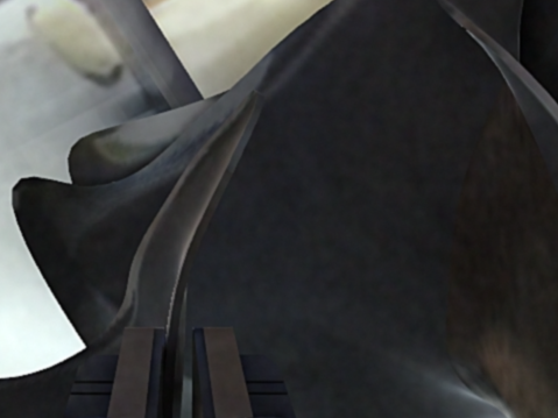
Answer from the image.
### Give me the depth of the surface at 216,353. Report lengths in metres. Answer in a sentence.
From the lens, the surface at 216,353 is about 0.134 m away.

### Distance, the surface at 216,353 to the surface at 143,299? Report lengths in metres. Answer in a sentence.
The distance separating the surface at 216,353 and the surface at 143,299 is roughly 0.062 m.

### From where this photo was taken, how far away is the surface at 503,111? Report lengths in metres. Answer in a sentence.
The surface at 503,111 appears at a camera distance of 0.199 m.

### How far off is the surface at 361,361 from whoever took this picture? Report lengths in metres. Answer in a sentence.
The surface at 361,361 is at a depth of 0.261 m.

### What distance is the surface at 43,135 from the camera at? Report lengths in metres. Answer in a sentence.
In camera coordinates, the surface at 43,135 has a depth of 0.299 m.

